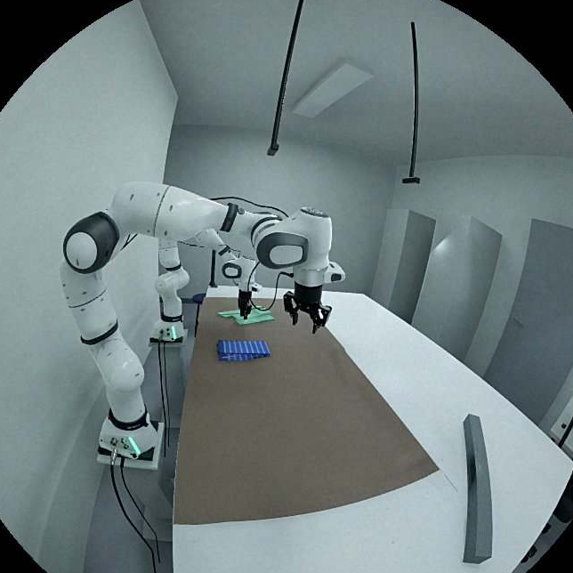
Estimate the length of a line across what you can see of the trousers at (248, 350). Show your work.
Actual size ≈ 24.1 cm
Edge pixels: (217, 350), (268, 350)
Apparent size = 268 − 217 = 51 px
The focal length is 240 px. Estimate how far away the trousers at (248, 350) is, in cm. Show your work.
Distance = focal length × actual size / apparent size = 240 × 24.1 / 51 = 113.4 cm
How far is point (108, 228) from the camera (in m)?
0.329
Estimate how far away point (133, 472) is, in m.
0.630
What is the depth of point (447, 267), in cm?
193.7
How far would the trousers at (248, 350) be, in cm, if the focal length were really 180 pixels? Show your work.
Distance = focal length × actual size / apparent size = 180 × 24.1 / 51 = 85.1 cm
